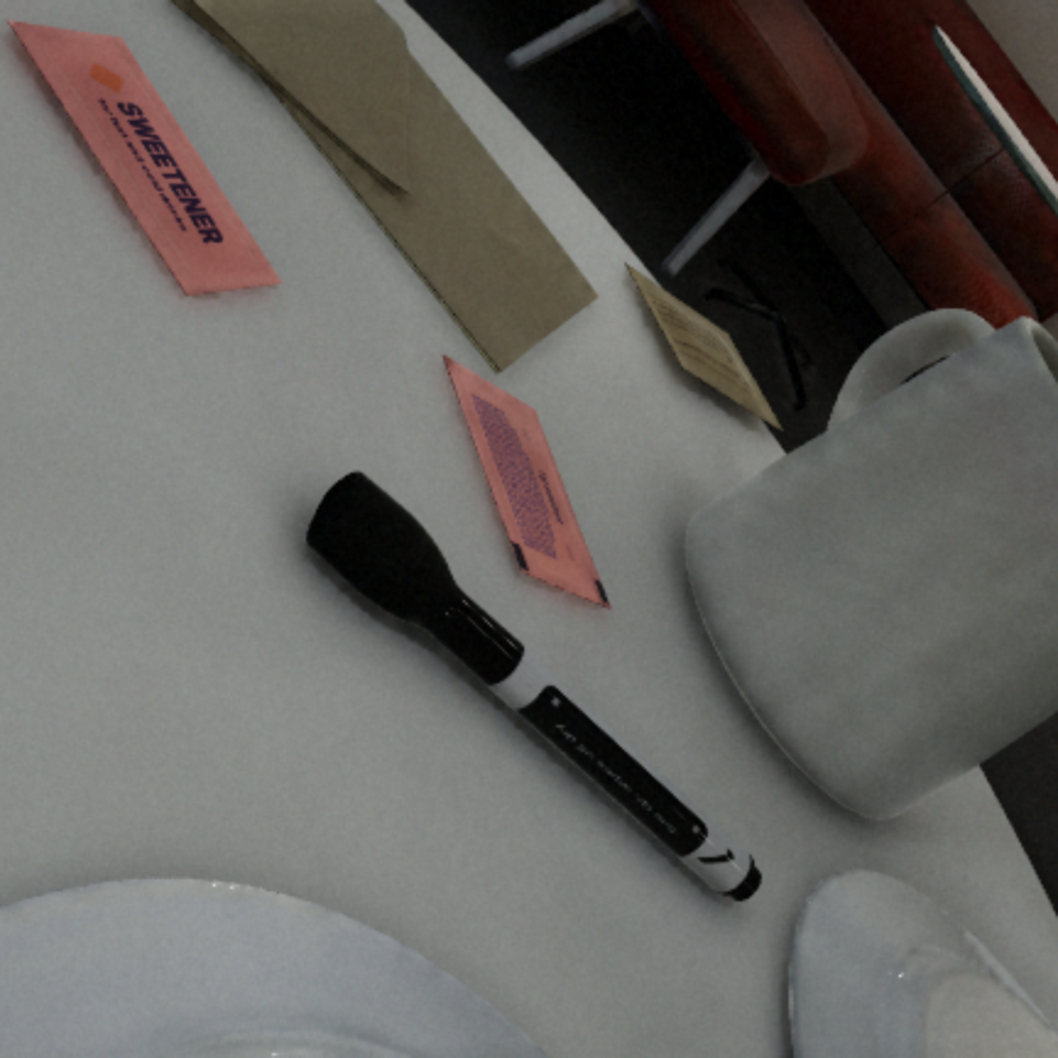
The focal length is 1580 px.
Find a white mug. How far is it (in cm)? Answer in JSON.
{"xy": [811, 591], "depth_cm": 38.7}
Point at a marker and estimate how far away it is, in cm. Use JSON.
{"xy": [633, 789], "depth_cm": 30.9}
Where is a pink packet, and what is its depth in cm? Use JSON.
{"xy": [202, 258], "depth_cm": 30.6}
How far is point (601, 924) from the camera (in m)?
0.287
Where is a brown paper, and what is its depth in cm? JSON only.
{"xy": [478, 231], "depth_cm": 43.9}
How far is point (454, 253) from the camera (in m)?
0.414
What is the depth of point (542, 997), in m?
0.259
